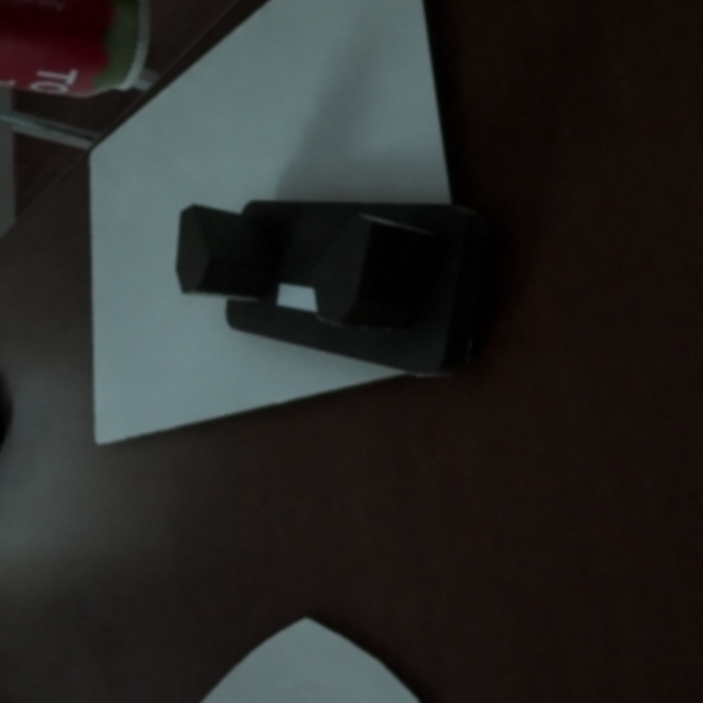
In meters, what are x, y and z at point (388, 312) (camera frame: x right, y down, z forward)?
(0.013, -0.013, 0.230)

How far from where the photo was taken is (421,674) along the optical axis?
264 mm

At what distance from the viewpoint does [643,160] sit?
204mm

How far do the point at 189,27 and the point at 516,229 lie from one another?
6.525 feet

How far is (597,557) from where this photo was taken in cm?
21.3

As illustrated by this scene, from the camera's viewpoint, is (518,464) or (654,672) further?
(518,464)

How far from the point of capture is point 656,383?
0.658 feet

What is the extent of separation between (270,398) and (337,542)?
7.2 cm

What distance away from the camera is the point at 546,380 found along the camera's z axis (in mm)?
228

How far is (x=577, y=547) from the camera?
21.8 cm

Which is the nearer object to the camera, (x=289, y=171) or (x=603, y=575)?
(x=603, y=575)

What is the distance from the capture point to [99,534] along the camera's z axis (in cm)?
46.0

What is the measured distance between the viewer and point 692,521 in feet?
0.631

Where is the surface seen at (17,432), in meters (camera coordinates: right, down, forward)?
(-0.260, 0.062, 0.573)

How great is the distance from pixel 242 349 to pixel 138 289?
0.376 feet

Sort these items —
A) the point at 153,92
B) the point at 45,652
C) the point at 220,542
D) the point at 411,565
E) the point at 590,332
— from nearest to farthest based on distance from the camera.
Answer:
the point at 590,332
the point at 411,565
the point at 220,542
the point at 153,92
the point at 45,652

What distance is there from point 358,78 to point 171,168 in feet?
0.511
